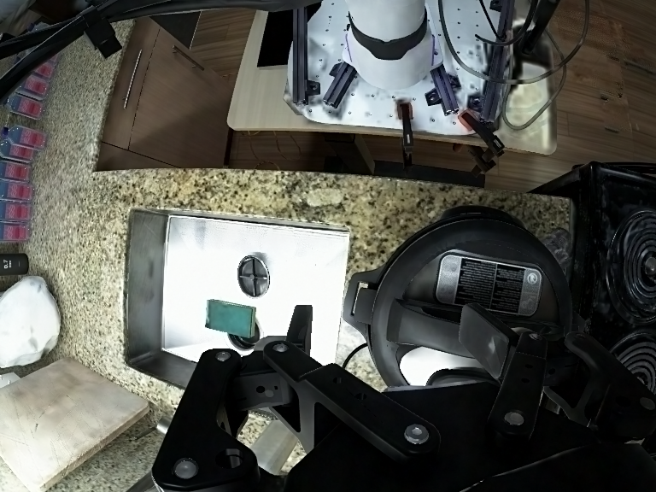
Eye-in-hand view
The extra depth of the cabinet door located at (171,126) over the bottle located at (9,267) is 0.327 metres.
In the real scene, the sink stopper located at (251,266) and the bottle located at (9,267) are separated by 0.849 metres, point to point.
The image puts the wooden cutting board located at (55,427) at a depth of 0.463 metres.
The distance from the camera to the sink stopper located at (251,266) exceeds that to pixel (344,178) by 0.193 metres.
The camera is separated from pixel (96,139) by 0.714 metres.
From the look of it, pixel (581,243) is 0.431 metres from the camera.
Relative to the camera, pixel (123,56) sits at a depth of 0.724 metres.
